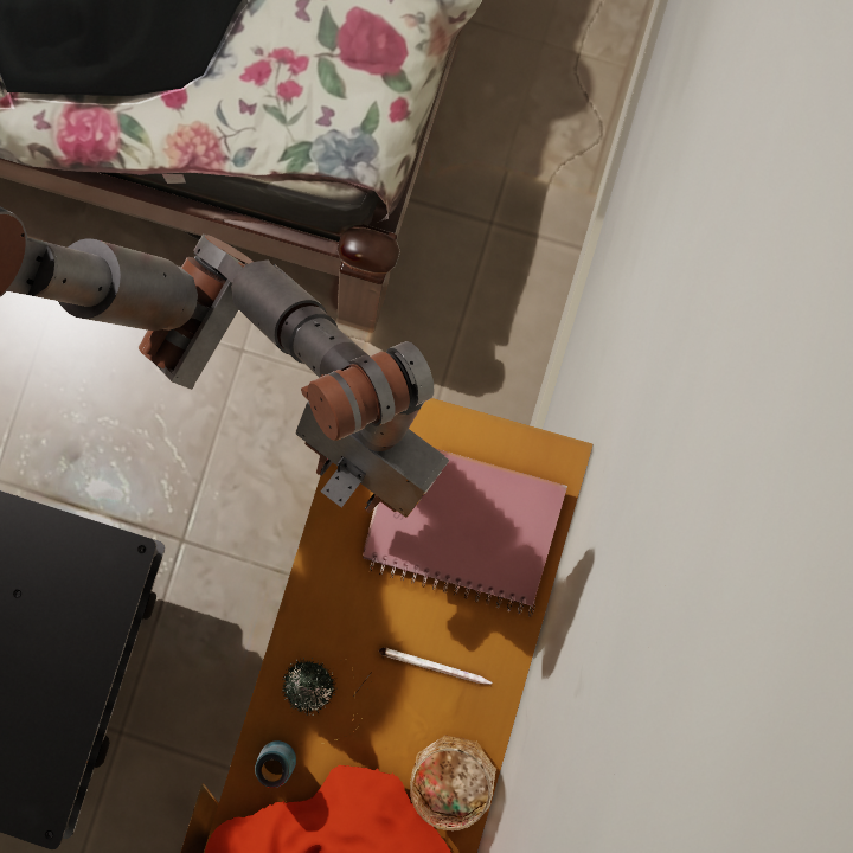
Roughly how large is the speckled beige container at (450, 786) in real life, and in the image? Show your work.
Actual size ≈ 8.7 cm
Opposite edges: (411, 775), (492, 791)
Apparent size = √((492 − 411)² + (791 − 775)²) = 83 px
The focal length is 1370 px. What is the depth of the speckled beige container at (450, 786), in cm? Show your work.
Depth = focal length × actual size / apparent size = 1370 × 8.7 / 83 = 143.6 cm
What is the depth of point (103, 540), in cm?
202.4
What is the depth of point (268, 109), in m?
1.987
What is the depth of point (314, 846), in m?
1.534
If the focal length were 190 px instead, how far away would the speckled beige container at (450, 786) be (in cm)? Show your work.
Depth = focal length × actual size / apparent size = 190 × 8.7 / 83 = 19.9 cm
